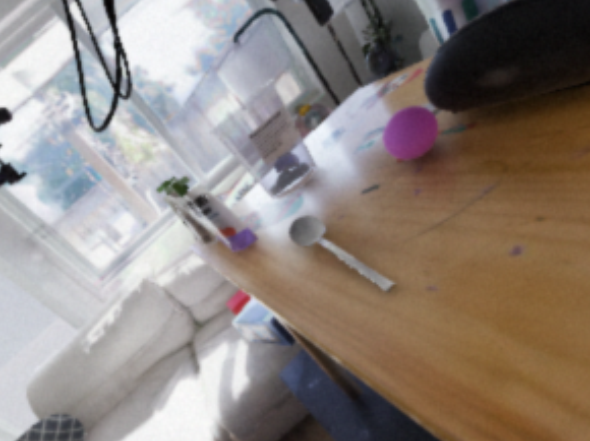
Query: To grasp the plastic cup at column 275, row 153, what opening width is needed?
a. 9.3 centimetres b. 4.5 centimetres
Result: a
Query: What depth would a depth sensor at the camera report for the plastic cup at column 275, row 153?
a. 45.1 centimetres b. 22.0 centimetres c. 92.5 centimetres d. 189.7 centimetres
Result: a
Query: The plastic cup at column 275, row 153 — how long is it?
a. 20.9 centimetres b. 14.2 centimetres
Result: b
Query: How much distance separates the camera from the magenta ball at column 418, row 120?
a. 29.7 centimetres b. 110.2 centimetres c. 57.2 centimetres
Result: a
